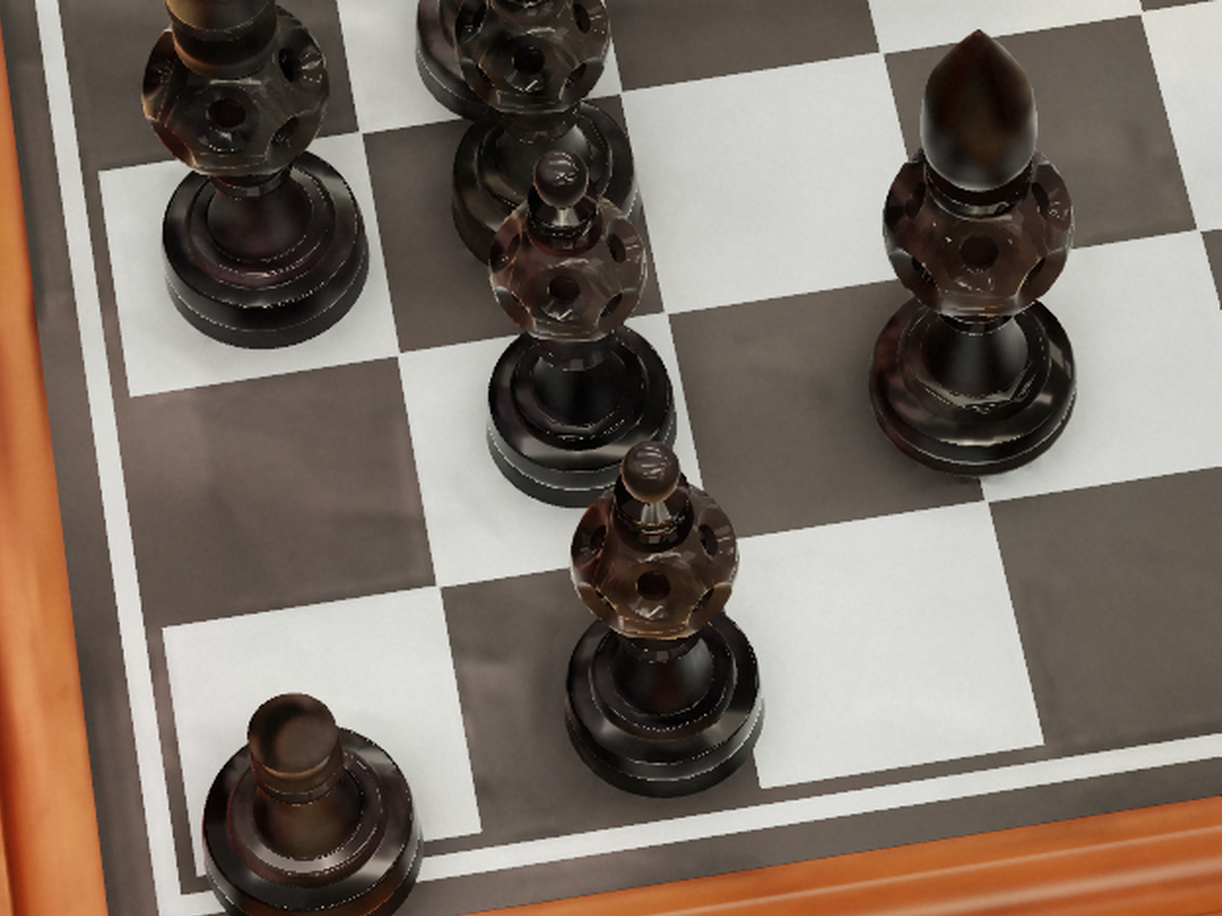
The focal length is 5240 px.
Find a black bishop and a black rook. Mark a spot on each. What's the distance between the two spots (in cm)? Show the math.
Black bishop: pixel (967, 314), depth ≈ 71.7 cm
Black rook: pixel (267, 208), depth ≈ 75.7 cm
Gap across the image ≈ 9.9 cm
Depth gap = 75.7 - 71.7 = 4.0 cm
Distance = √(gap across the image² + depth gap²) = √(9.9² + 4.0²) = 10.7 cm
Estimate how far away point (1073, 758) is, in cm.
73.1
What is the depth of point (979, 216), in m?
0.705
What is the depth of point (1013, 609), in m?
0.743
